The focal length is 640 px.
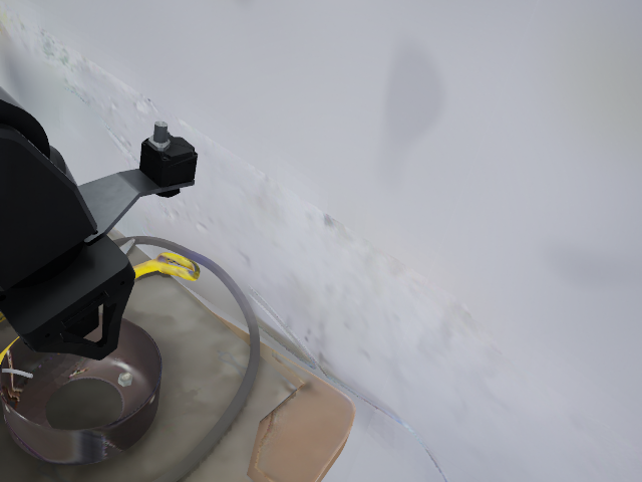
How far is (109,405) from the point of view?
47.3 centimetres

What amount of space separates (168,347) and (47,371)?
9.1 cm

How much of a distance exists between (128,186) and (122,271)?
0.060 meters

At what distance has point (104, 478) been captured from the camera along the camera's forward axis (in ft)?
1.404

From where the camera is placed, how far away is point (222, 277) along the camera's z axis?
0.590 metres

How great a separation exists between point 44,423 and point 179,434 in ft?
0.304

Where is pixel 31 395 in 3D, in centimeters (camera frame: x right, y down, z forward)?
(-20.9, 11.1, 46.6)

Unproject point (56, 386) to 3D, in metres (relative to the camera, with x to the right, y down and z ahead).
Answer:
(-0.195, 0.107, 0.476)

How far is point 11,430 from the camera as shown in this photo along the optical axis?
42.3cm

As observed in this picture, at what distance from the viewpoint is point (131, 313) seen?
54.7 centimetres

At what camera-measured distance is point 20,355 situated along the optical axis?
0.458 m

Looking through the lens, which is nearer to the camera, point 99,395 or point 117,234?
point 99,395

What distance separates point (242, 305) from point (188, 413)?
11.8 cm

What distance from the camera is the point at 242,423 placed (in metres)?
0.484

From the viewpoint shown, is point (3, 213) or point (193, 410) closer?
point (3, 213)

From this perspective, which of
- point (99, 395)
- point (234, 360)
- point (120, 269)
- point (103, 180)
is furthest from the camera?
point (234, 360)

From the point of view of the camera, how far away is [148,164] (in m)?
0.384
